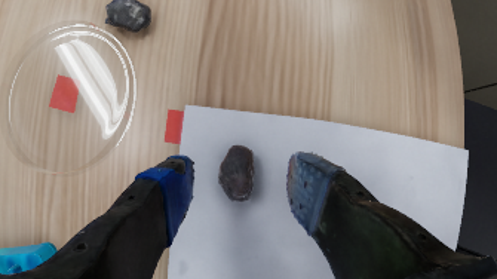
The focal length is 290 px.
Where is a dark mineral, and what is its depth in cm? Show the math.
Position in the image: (233, 169)
Edges: (236, 145), (236, 201)
Size in the image = 201 − 145 = 56 px
True size ≈ 2.9 cm
Distance = focal length × true size / size in the image = 290 × 2.9 / 56 = 15.0 cm
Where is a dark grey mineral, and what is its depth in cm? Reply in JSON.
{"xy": [120, 9], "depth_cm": 14.5}
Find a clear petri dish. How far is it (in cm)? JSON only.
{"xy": [71, 74], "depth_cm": 15.8}
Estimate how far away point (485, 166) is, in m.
0.38
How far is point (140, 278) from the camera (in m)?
0.08
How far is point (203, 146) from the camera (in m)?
0.16
